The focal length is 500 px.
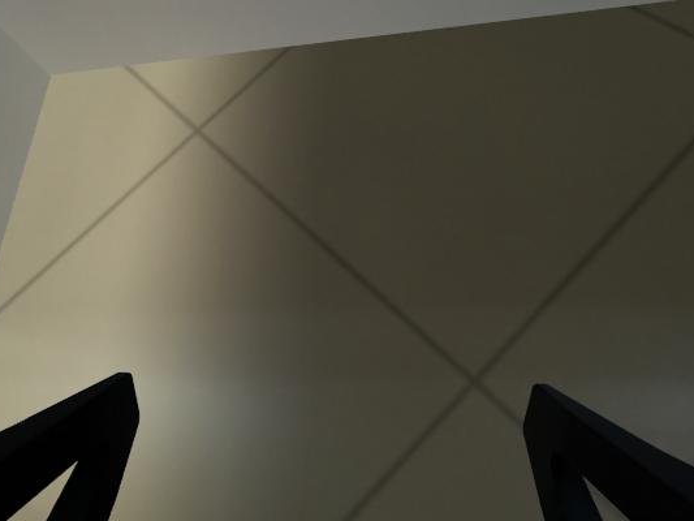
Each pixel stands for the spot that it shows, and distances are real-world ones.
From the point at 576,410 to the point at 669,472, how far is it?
2.3 cm

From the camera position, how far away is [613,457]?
0.264ft

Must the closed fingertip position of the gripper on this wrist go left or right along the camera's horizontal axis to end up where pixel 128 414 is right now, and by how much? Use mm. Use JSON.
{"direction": "left", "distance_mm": 45}

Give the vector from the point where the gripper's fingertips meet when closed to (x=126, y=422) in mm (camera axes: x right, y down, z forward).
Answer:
(-45, 4, -6)

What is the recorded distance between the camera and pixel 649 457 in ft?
0.251

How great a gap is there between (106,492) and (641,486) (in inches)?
3.78

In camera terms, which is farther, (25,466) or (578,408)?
(578,408)

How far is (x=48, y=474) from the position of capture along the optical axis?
0.080 metres

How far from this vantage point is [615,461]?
0.080 m

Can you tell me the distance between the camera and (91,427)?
0.092 m

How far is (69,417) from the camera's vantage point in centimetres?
8.5

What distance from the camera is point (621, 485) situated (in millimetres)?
78

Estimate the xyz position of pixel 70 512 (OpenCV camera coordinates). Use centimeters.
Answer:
(-5.2, 4.8, 9.2)

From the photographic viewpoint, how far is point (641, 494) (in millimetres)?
74

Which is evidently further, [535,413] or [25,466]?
[535,413]

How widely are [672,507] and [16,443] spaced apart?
0.094 metres

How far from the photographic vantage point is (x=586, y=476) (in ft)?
0.289

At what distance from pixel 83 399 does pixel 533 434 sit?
0.093 m

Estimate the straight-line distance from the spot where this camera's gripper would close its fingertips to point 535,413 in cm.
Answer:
4.5

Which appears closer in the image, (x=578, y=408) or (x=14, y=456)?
(x=14, y=456)

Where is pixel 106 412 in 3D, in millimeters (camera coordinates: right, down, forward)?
(-48, 30, 98)

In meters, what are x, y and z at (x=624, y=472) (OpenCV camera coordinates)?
(0.043, 0.033, 0.078)

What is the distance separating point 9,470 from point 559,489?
96mm
